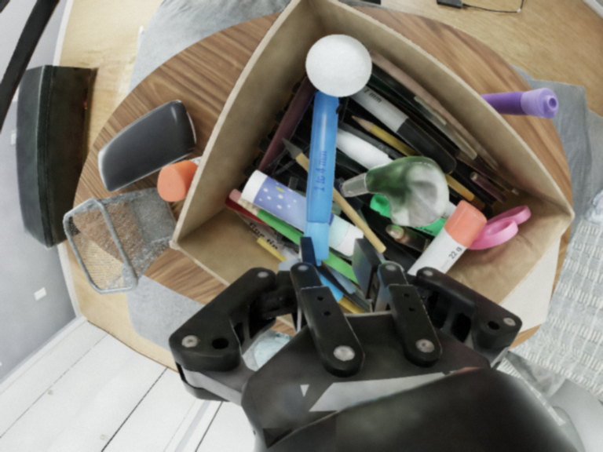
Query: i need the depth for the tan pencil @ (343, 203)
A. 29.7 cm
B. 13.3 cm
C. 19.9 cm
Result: C.
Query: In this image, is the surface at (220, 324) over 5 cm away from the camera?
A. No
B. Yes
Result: B.
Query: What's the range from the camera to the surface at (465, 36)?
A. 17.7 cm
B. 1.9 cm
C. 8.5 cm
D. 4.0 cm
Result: A.
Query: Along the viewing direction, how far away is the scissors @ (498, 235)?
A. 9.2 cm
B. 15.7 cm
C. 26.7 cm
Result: B.
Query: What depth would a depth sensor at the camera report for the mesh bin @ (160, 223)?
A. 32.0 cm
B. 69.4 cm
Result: A.
